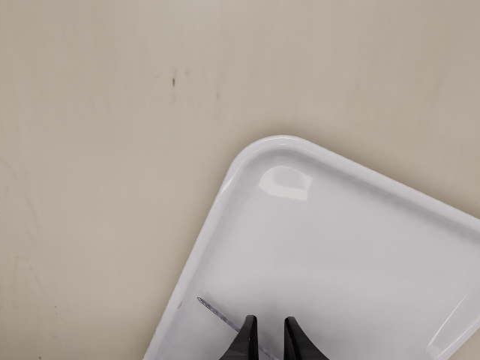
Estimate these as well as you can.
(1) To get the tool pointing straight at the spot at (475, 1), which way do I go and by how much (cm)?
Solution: Right 9.5 cm, then up 16.7 cm.
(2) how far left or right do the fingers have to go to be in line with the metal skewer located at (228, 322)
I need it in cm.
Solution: Left 2.6 cm.
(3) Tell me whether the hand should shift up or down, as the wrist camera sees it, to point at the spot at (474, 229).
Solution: Up.
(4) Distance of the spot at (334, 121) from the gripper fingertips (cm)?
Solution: Approx. 12.0 cm.
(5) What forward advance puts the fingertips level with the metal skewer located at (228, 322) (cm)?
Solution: Approx. 4.0 cm.
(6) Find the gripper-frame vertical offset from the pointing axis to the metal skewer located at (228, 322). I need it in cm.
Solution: Down 1.7 cm.
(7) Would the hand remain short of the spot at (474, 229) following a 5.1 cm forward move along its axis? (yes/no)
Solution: No.
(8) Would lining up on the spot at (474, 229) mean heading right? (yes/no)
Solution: Yes.
